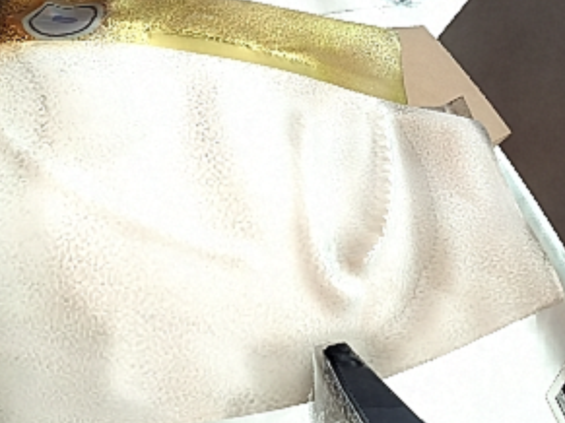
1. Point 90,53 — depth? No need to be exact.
9 cm
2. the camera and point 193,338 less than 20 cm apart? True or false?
true
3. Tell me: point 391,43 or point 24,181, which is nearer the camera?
point 24,181
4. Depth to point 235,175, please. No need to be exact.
9 cm
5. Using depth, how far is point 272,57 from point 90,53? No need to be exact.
5 cm
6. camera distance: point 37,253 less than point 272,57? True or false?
true
